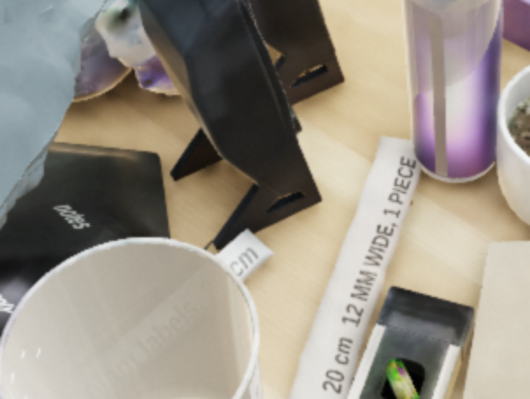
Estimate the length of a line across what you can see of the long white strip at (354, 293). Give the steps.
Physical size ≈ 2.5 cm
Edge pixels: (328, 285), (377, 301)
Apparent size = sqrt((377 - 328)^2 + (301 - 285)^2) = 52 px
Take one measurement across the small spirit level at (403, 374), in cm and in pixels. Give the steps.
Physical size ≈ 4.4 cm
Edge pixels: (361, 360), (452, 390)
Apparent size = sqrt((452 - 361)^2 + (390 - 360)^2) = 96 px
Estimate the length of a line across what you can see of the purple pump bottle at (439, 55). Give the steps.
Physical size ≈ 4.6 cm
Edge pixels: (405, 55), (501, 55)
Apparent size = 501 - 405 = 96 px
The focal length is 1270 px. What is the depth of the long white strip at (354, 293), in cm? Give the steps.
Distance from the camera = focal length * physical size / apparent size = 1270 * 2.5 / 52 = 61.1 cm
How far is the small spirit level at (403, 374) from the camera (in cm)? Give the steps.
Distance from the camera = focal length * physical size / apparent size = 1270 * 4.4 / 96 = 58.2 cm
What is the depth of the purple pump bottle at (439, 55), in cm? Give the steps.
Distance from the camera = focal length * physical size / apparent size = 1270 * 4.6 / 96 = 60.9 cm
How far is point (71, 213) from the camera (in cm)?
63.8
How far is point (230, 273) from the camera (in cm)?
50.2
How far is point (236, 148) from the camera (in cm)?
60.5
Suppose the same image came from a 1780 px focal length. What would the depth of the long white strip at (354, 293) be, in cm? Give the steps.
Distance from the camera = focal length * physical size / apparent size = 1780 * 2.5 / 52 = 85.6 cm
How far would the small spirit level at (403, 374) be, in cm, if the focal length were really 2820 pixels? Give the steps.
Distance from the camera = focal length * physical size / apparent size = 2820 * 4.4 / 96 = 129.3 cm
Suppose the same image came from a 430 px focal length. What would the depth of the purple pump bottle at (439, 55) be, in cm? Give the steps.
Distance from the camera = focal length * physical size / apparent size = 430 * 4.6 / 96 = 20.6 cm
